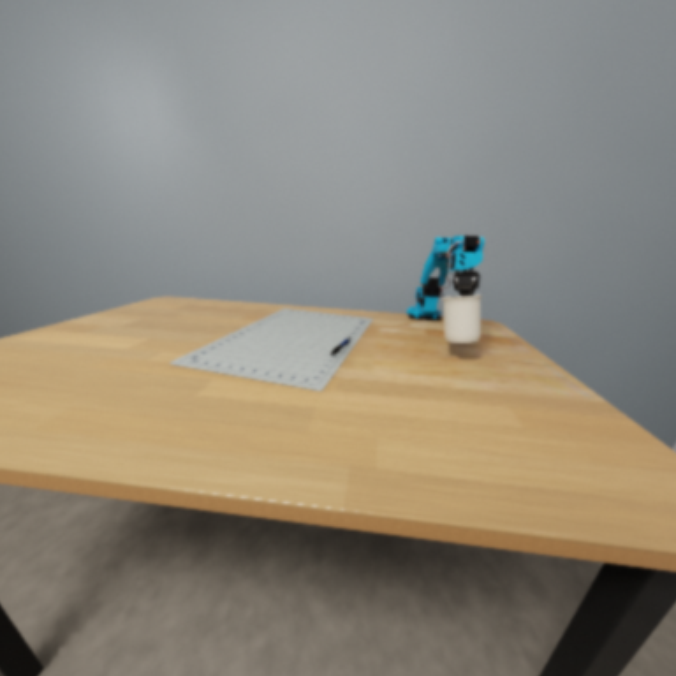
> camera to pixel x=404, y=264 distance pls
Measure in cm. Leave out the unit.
103.5
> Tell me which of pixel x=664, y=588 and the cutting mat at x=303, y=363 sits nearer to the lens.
pixel x=664, y=588
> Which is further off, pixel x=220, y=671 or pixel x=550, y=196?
pixel x=550, y=196
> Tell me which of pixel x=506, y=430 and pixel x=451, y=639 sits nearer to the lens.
pixel x=506, y=430
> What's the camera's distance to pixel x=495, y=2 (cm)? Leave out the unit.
75.9
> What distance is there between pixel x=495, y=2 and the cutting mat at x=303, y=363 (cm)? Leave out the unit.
111.4
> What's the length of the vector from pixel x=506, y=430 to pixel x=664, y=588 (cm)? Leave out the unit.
21.8
